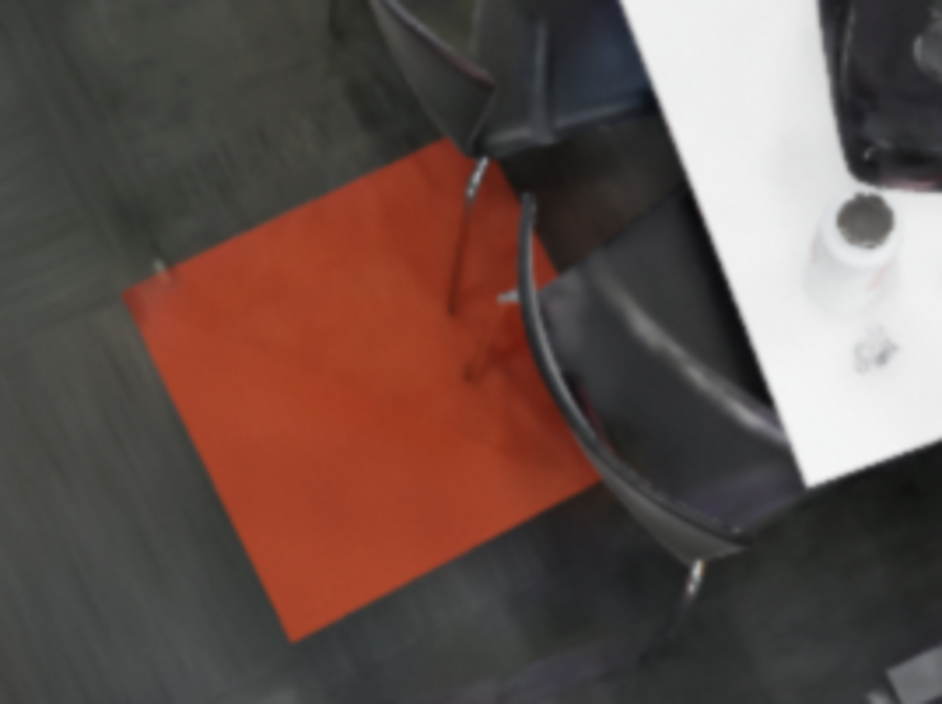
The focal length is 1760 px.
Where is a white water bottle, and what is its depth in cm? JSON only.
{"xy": [838, 285], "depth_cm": 194.0}
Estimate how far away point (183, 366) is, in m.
2.707
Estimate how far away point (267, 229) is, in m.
2.767
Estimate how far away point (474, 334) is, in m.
2.751
